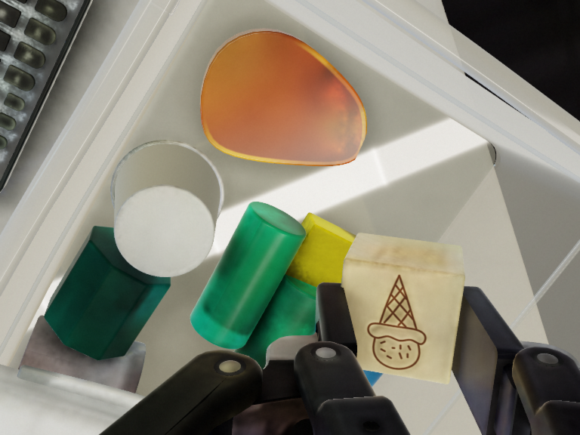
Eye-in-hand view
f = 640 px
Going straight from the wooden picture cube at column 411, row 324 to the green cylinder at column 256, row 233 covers 12cm.
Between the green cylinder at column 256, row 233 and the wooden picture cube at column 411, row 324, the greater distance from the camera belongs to the green cylinder.
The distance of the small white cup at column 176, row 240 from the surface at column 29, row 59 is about 9cm.
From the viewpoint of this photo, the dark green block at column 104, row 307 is 26cm away.
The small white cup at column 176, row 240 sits 25cm from the camera.
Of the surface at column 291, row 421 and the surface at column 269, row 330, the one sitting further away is the surface at column 269, row 330.
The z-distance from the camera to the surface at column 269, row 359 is 13cm.
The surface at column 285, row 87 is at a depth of 27cm.
